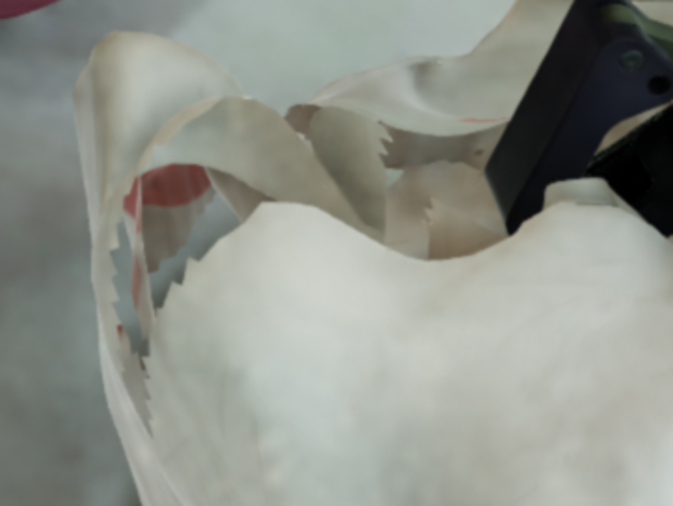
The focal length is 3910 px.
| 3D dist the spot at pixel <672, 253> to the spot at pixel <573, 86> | 11.5 cm. |
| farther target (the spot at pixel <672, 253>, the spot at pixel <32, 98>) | The spot at pixel <32, 98>. |
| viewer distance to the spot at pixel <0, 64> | 116.5 cm. |
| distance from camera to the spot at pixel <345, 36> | 124.2 cm. |
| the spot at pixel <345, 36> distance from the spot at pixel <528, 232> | 44.0 cm. |
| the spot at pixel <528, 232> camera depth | 80.8 cm. |
